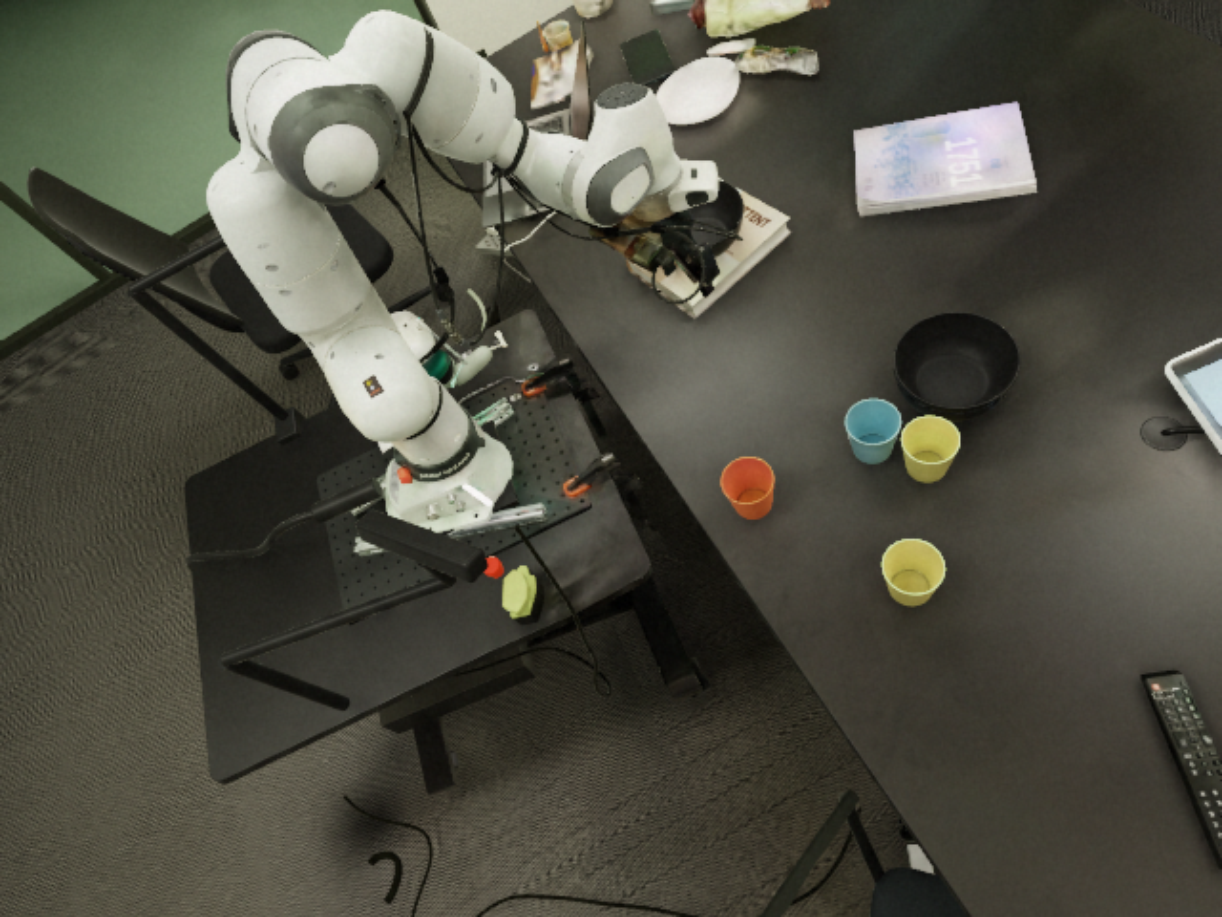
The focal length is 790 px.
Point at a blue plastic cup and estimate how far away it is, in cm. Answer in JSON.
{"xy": [863, 428], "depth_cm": 120.1}
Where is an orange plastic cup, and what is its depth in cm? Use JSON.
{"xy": [757, 486], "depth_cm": 121.4}
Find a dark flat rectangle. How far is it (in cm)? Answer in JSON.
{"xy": [640, 52], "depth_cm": 180.8}
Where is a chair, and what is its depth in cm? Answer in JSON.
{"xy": [125, 251], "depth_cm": 194.0}
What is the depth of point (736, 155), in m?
1.58
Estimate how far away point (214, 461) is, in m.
2.60
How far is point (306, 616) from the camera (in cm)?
131.0
